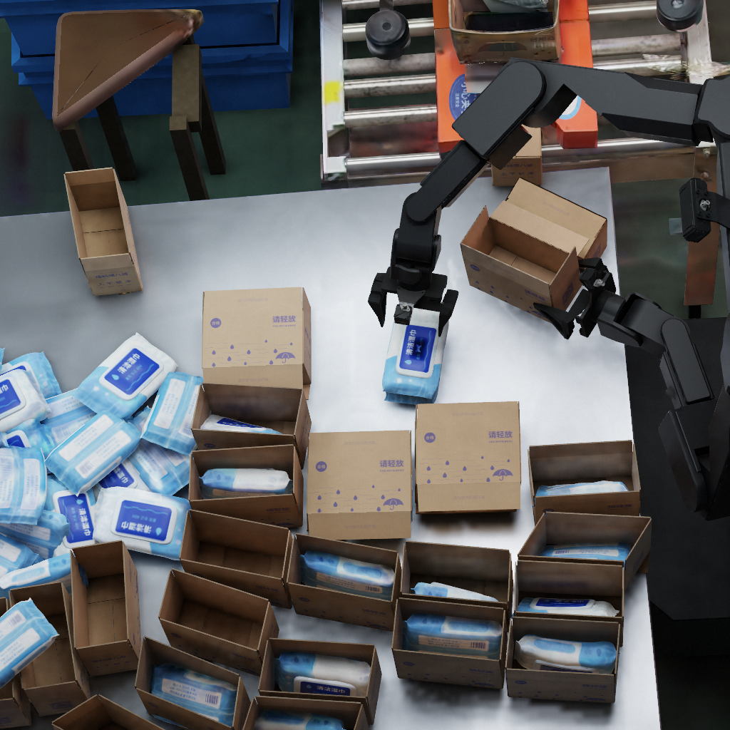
Tell me the distance between the camera and the stool at pixel (99, 58). Round it.
Answer:
The stool at pixel (99, 58) lies at roughly 505 centimeters from the camera.
The blue white wipe pack at pixel (137, 371) to the stool at pixel (99, 58), how far? Round it.
Answer:
The blue white wipe pack at pixel (137, 371) and the stool at pixel (99, 58) are 78 centimeters apart.
Depth of the blue white wipe pack at pixel (137, 371) from the viewer? Round it.
Answer:
The distance between the camera and the blue white wipe pack at pixel (137, 371) comes out to 456 centimeters.
What distance is the surface at (461, 269) from the camera at? Round it.
Answer:
Measured from the camera, the surface at (461, 269) is 466 centimeters away.
In this picture, how far from the camera is the brown carton at pixel (458, 438)? Round it.
Answer:
From the lens, the brown carton at pixel (458, 438) is about 443 centimeters away.
Range to the surface at (177, 722)? Round it.
Answer:
The camera is separated from the surface at (177, 722) by 432 centimeters.
